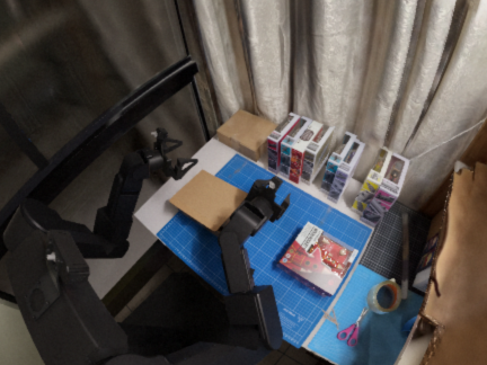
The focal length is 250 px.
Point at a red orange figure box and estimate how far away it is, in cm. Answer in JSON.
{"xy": [304, 141], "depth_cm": 78.4}
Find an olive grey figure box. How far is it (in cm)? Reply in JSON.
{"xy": [311, 160], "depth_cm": 77.7}
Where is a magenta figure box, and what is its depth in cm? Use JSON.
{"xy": [372, 212], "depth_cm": 69.5}
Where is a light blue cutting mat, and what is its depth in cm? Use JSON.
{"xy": [381, 348], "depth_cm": 48.3}
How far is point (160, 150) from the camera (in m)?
0.682
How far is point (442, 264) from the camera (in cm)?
33.7
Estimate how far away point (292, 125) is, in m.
0.838
